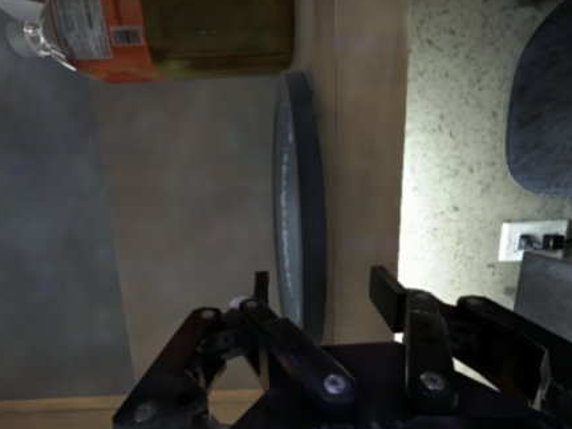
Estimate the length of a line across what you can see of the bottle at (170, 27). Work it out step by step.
Real span ≈ 27.7 cm
Opposite edges: (28, 31), (295, 24)
Apparent span = √((295 - 28)² + (31 - 24)²) = 267 px
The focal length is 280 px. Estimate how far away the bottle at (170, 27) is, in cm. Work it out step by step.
Depth = focal length × real span / apparent span = 280 × 27.7 / 267 = 29.0 cm
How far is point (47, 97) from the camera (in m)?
0.39
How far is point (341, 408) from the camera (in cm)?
6.8
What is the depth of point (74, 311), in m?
0.42
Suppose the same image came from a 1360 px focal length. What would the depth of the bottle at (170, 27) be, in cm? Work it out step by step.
Depth = focal length × real span / apparent span = 1360 × 27.7 / 267 = 141.1 cm
